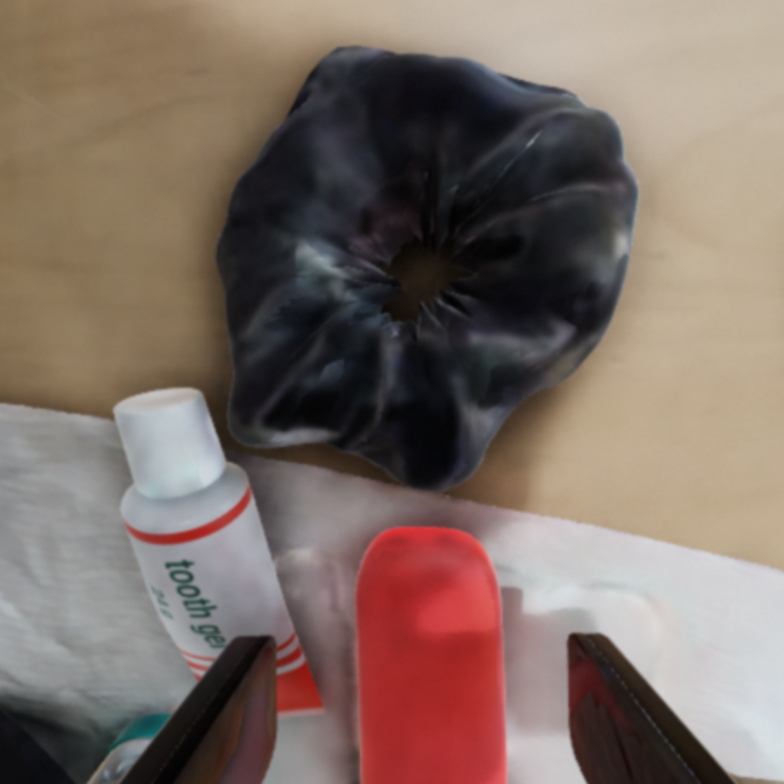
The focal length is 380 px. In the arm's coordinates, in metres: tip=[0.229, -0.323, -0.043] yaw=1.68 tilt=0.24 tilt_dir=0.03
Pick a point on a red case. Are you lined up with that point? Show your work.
Red case: pixel (433, 704)
Spot straight below the gripper: (422, 613)
Offset right in the image ≈ 0.003 m
Offset up in the image ≈ -0.025 m
Image right, in the arm's axes = (cos(yaw), sin(yaw)) = (cos(1.68), sin(1.68)) = (-0.109, 0.994)
Image up, in the arm's axes = (-sin(yaw), cos(yaw)) = (-0.994, -0.109)
Move = offset right × image right + offset up × image up = 0.003 × (-0.109, 0.994) + (-0.025) × (-0.994, -0.109) = (0.025, 0.006) m
Goal = tip + move = (0.229, -0.323) + (0.025, 0.006) = (0.254, -0.317) m
Length of the move = √(0.025² + 0.006²) = 0.026 m
Lined up (within 0.02 m)? 0.026 ≥ 0.02, so no
